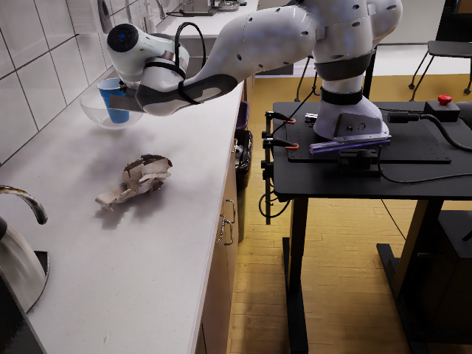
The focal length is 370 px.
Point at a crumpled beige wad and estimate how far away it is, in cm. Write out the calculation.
Position in the image: (156, 167)
Edges: (99, 204), (169, 160)
Size in the image = sqrt((169 - 99)^2 + (204 - 160)^2) = 83 px
Actual size: about 18.6 cm
Distance = focal length * actual size / size in the image = 370 * 18.6 / 83 = 82.9 cm
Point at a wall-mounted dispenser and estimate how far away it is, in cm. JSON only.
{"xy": [105, 13], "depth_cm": 141.9}
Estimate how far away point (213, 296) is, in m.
1.011
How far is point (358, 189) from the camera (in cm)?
96.4
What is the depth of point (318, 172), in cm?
103.6
